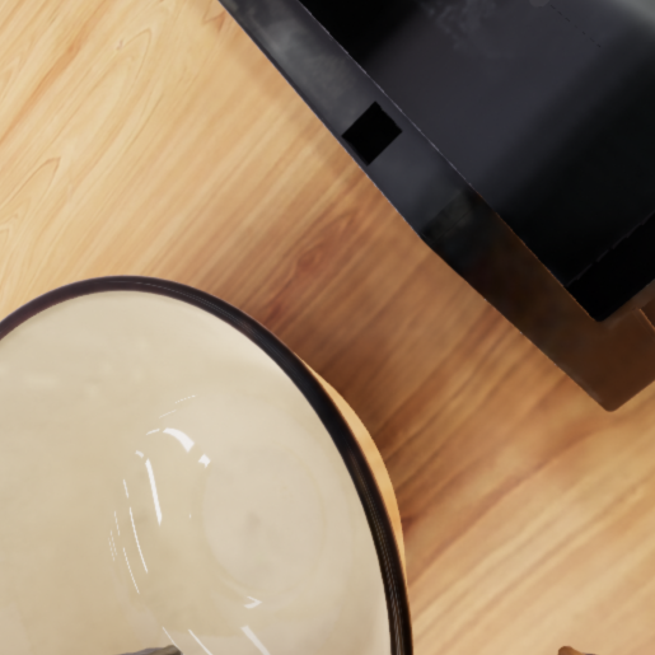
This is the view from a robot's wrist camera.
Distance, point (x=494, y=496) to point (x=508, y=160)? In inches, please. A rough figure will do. 4 inches
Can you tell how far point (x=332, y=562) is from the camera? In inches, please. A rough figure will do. 6 inches
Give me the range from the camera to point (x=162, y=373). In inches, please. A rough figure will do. 6 inches
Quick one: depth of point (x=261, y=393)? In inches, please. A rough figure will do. 6 inches
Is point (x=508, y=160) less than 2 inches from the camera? No
